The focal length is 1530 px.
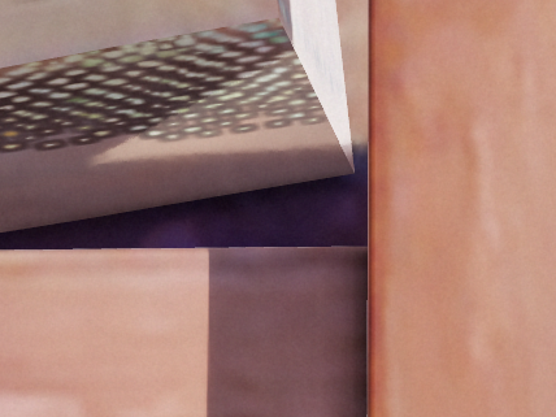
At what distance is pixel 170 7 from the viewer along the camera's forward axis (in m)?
0.234

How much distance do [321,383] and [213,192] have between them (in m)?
0.169

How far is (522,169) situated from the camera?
0.140 m

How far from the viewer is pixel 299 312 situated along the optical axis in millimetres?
158

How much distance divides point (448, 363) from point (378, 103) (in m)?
0.025

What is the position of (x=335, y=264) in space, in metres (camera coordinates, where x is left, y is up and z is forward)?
(-0.006, -0.006, 0.158)

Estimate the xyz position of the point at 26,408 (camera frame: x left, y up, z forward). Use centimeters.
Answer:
(2.6, -2.1, 15.9)

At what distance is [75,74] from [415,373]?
12.0 centimetres

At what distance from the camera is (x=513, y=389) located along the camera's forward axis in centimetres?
13.7

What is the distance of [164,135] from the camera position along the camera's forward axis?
28.0 centimetres

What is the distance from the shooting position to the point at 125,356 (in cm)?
15.9

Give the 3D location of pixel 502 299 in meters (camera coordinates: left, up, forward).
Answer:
(-0.020, -0.008, 0.138)

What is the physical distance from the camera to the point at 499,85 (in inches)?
5.56

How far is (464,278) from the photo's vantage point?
13.9 centimetres

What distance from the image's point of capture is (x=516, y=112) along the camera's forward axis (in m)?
0.141
